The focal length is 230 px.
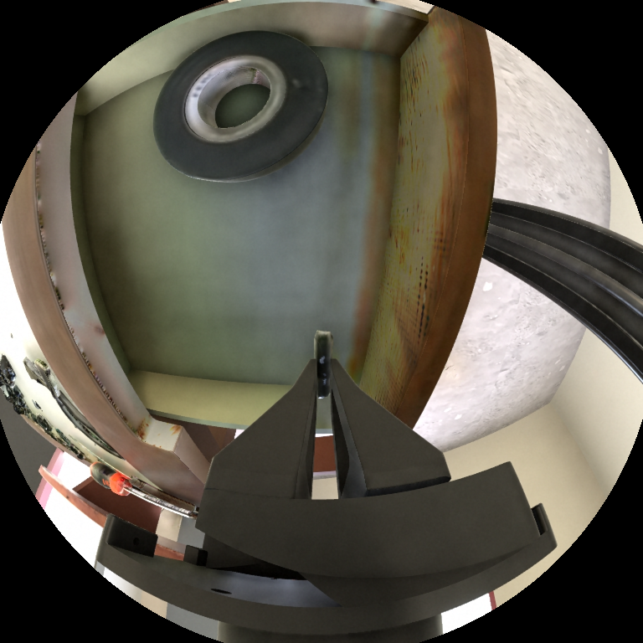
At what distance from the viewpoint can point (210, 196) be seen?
93 millimetres

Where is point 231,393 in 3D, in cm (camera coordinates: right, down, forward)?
(-6.2, 5.0, 14.5)

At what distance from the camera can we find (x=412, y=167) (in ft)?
0.23

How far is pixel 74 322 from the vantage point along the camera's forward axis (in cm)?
6.4

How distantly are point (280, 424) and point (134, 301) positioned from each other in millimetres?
137

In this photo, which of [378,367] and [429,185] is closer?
[429,185]

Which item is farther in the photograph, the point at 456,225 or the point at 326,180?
the point at 326,180

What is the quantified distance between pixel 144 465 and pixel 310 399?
194 millimetres

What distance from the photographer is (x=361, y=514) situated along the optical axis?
0.03 m

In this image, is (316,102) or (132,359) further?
(132,359)

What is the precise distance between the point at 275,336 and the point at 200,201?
0.09 metres

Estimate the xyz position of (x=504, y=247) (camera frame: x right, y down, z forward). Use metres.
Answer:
(0.258, -0.104, 0.243)

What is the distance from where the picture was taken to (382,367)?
0.11m

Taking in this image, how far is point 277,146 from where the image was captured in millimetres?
69

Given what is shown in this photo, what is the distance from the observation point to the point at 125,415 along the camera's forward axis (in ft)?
0.31

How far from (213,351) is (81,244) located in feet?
0.41

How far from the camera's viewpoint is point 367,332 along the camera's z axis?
5.36 inches

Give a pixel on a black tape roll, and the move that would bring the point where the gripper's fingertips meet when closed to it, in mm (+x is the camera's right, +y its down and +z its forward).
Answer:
(233,149), offset (-35, -90, -47)
